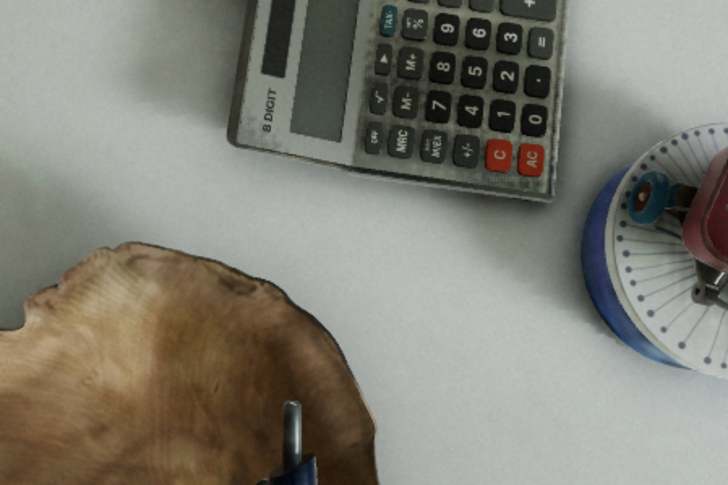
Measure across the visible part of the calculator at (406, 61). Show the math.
Real span ≈ 14.2 cm
Opposite edges: (241, 36), (562, 86)
Span in the image = √((562 - 241)² + (86 - 36)²) = 325 px
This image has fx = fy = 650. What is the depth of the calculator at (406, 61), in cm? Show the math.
Distance from the camera = focal length × real span / span in the image = 650 × 14.2 / 325 = 28.4 cm
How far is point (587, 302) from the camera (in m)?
0.282
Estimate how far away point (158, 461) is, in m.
0.258
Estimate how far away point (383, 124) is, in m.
0.278
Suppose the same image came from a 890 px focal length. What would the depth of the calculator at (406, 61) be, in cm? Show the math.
Distance from the camera = focal length × real span / span in the image = 890 × 14.2 / 325 = 38.9 cm
